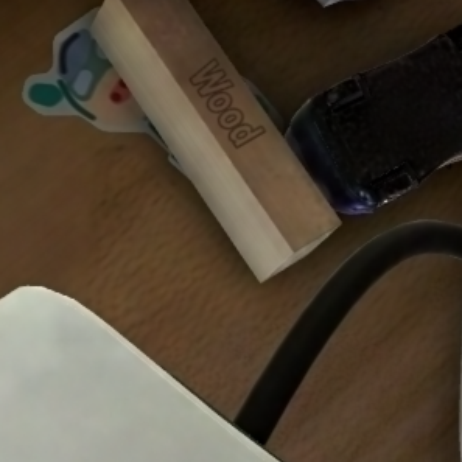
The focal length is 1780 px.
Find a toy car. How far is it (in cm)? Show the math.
Pixel: (371, 156)
Edge pixels: (387, 62), (442, 166)
Apparent size = sqrt((442 - 387)**2 + (166 - 62)**2) = 118 px
True size ~ 2.8 cm
Depth = focal length * true size / apparent size = 1780 * 2.8 / 118 = 42.2 cm
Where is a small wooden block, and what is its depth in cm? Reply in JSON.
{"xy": [238, 143], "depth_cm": 41.2}
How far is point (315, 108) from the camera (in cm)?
41.6
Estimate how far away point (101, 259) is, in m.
0.426
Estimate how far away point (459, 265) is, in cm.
43.9
